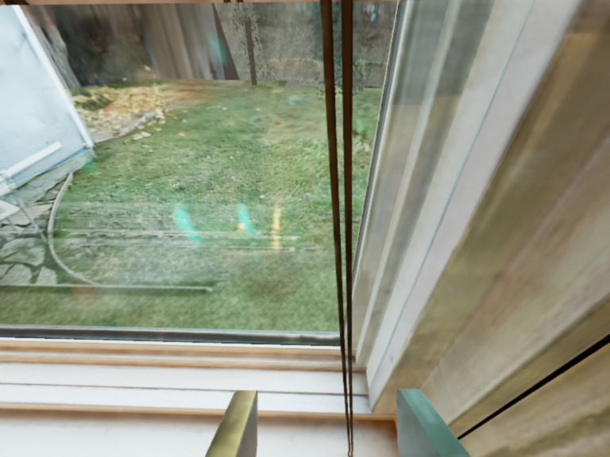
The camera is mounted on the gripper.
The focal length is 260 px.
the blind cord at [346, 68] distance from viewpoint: 3.5 cm
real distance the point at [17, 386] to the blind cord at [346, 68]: 47.6 cm
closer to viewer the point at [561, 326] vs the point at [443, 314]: The point at [561, 326]
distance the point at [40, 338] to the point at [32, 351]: 2.0 cm
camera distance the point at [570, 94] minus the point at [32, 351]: -24.2 cm
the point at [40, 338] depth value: 32.0 cm
